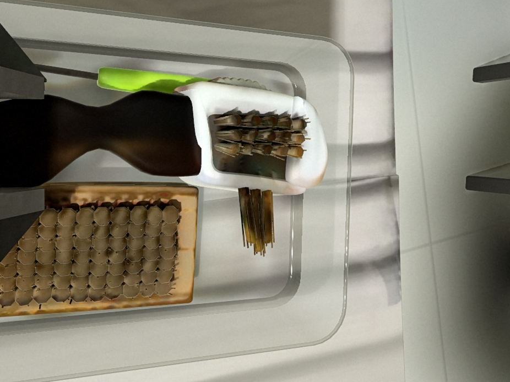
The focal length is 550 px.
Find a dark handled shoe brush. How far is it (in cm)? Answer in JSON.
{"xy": [239, 149], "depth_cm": 18.2}
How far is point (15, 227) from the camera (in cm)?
14.2
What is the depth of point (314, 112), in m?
0.209
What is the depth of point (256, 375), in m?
0.257
